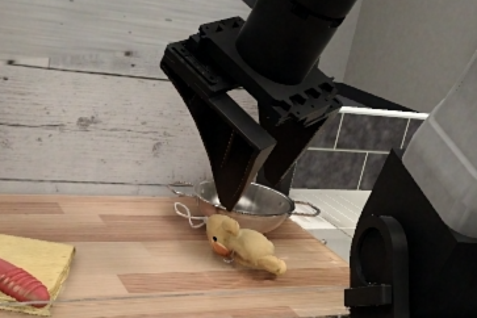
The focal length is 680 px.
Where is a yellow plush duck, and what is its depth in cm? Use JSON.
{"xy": [220, 229], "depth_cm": 56.8}
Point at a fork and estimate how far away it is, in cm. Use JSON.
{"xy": [17, 277], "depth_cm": 44.5}
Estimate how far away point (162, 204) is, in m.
0.681
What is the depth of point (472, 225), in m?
0.247
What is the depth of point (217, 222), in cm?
57.2
